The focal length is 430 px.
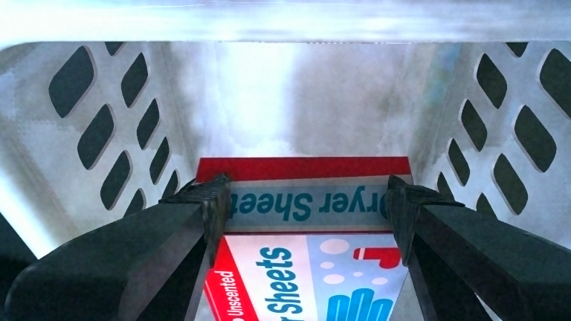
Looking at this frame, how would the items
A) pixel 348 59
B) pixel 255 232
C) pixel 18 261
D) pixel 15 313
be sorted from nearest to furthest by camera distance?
1. pixel 15 313
2. pixel 255 232
3. pixel 348 59
4. pixel 18 261

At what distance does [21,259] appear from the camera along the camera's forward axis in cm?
37.1

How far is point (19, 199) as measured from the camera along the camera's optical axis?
0.130m

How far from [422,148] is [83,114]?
18.3 cm

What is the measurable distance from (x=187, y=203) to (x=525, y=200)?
261 millimetres

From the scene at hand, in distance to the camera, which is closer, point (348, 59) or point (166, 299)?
point (166, 299)

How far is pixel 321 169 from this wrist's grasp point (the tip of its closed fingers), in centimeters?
1.1

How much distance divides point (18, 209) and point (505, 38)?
0.139 m

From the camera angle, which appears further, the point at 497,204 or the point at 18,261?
the point at 18,261

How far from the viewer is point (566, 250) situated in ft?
0.286

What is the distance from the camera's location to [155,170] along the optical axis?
0.286 m

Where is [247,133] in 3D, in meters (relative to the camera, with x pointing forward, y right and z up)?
(0.252, -0.022, 0.016)

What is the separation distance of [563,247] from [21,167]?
0.141 m

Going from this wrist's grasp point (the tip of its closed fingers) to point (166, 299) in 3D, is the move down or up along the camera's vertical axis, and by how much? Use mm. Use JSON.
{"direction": "down", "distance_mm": 28}

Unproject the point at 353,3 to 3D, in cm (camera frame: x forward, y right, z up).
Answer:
(8.3, 1.3, 3.0)

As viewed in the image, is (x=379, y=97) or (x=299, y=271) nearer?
(x=299, y=271)

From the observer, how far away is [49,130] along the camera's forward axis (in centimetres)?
13.8

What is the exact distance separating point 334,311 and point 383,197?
0.066 m

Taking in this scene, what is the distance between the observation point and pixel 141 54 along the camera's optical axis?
0.734 ft

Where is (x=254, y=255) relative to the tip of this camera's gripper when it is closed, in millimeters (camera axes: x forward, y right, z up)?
(1, -19, -25)

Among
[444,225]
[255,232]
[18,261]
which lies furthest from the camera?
[18,261]

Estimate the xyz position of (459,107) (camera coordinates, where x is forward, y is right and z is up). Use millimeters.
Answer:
(214, 86, 26)

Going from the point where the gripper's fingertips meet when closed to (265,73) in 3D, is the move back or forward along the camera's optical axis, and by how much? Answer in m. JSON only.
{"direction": "forward", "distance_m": 0.072}

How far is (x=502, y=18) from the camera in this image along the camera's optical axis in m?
0.083

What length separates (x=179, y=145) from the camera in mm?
250

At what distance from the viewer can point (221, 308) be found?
0.185 m
